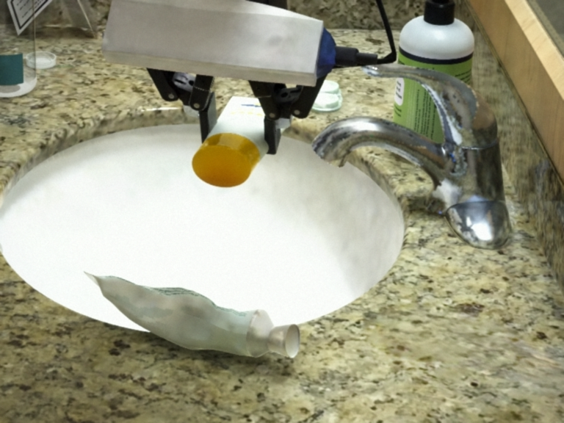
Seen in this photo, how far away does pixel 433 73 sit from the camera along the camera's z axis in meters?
1.25

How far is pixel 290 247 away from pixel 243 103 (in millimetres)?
337

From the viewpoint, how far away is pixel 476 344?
43.47 inches

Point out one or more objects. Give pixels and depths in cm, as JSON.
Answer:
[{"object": "metal tap", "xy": [476, 222], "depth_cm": 124.7}, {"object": "silver tap", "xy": [452, 96], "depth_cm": 125.2}, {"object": "crumpled white toothpaste tube", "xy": [182, 319], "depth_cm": 107.6}]

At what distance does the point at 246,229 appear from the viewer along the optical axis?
149.1 centimetres

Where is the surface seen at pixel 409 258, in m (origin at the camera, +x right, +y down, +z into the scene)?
(0.103, 0.038, 1.217)

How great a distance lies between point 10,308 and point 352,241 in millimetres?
422

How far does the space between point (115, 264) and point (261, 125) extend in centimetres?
37.1

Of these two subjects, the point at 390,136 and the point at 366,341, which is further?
the point at 390,136

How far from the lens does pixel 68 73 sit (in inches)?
60.67

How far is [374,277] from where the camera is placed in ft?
4.63

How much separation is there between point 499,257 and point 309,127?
0.29 meters

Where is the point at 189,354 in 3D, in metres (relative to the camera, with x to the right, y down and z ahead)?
(-0.066, 0.102, 1.076)

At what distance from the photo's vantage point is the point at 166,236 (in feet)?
4.83

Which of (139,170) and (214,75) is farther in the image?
(139,170)

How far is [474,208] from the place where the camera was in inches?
49.73

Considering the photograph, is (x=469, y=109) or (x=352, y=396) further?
(x=469, y=109)

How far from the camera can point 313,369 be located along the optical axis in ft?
3.49
